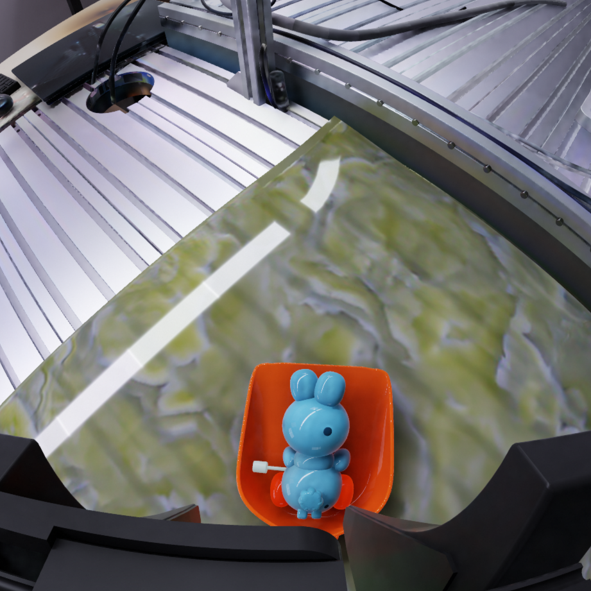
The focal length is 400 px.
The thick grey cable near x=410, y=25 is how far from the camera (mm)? Looks like 426 mm.
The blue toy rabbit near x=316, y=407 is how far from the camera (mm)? Looks like 221 mm.
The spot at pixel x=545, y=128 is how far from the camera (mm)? Looks like 360 mm.
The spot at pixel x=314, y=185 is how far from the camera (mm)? Looks like 377 mm.
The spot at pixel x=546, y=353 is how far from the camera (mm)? Looks like 299 mm.
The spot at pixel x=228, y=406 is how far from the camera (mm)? Looks like 284 mm.
